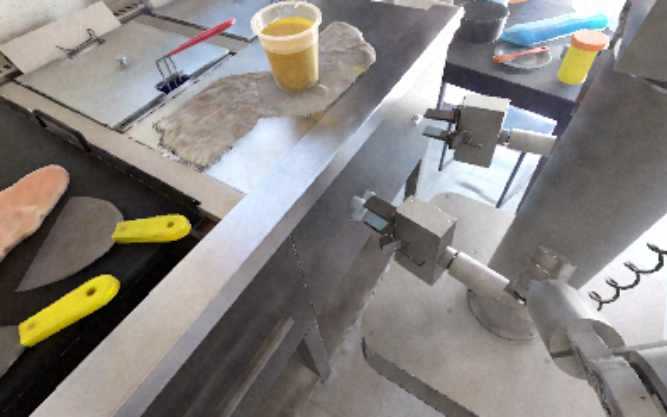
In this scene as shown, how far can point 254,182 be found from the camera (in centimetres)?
49.2

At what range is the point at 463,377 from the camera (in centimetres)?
73.1

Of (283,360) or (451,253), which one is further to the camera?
(283,360)

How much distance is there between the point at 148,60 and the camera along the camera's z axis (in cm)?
71.7

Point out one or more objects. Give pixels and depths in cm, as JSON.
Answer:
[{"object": "steel fryer lid", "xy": [95, 87], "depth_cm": 66.5}, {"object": "pink raw chicken fillet", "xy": [33, 200], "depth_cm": 48.3}, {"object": "grey cloth", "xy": [205, 114], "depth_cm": 58.4}, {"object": "wide yellow handled scraper", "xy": [90, 234], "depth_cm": 44.6}]

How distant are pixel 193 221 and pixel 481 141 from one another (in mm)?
592

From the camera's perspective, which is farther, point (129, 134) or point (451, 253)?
point (129, 134)

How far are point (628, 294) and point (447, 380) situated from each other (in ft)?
1.635

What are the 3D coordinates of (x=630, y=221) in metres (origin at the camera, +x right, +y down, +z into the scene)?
(0.380, 0.016, 0.433)

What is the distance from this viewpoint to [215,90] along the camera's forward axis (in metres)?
0.616

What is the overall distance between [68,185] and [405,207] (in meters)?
0.508

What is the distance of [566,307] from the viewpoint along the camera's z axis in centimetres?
34.2

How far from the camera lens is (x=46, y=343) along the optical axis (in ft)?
1.204

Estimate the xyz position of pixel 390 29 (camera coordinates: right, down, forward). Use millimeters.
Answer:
(123, -386, 737)

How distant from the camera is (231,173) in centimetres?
50.6

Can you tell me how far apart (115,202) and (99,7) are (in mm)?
610

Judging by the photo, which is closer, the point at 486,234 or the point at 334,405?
the point at 486,234

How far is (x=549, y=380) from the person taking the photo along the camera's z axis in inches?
28.15
